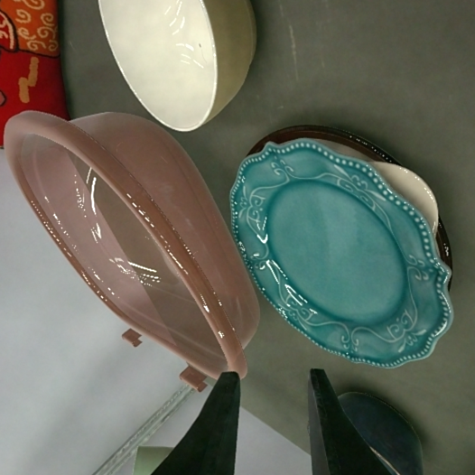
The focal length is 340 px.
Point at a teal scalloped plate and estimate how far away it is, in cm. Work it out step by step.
Location: (394, 293)
Edge pixels: (242, 161), (436, 343)
Size in the image = sqrt((436 - 242)**2 + (343 - 161)**2) = 266 px
True size ~ 19.9 cm
Distance from the camera = focal length * true size / size in the image = 340 * 19.9 / 266 = 25.4 cm
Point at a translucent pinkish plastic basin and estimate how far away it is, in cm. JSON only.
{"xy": [113, 172], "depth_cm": 26.3}
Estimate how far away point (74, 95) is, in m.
0.489
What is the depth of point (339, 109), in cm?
24.2
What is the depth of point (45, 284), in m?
0.689
